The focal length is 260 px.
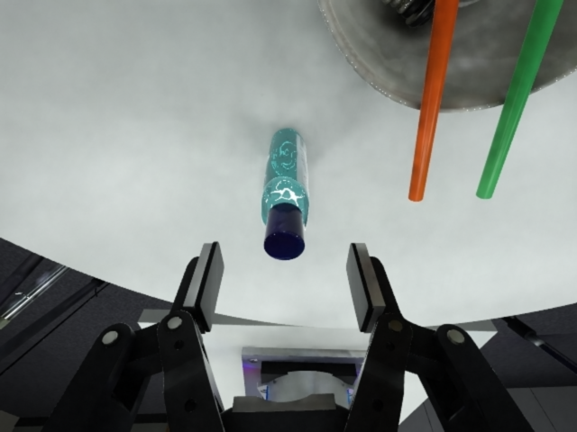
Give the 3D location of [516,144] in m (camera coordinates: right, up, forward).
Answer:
(0.196, 0.062, 0.228)

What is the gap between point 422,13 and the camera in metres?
0.148

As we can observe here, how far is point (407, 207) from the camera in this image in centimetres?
27.2

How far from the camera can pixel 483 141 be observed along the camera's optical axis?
227 millimetres

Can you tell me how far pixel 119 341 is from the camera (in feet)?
0.296

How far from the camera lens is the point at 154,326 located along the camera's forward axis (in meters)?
0.101

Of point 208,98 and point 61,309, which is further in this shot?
point 61,309

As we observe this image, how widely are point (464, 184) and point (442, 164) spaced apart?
0.036 m

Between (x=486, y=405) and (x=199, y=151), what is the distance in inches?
9.36

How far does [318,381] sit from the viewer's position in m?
0.453

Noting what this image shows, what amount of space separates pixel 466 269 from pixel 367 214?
165mm

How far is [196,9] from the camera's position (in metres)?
0.173

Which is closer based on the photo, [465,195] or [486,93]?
[486,93]

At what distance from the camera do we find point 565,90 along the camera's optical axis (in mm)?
201

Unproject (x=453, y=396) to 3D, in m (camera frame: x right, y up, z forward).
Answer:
(0.059, -0.065, 0.095)

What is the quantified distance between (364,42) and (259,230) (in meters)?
0.199

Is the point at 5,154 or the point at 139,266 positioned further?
the point at 139,266
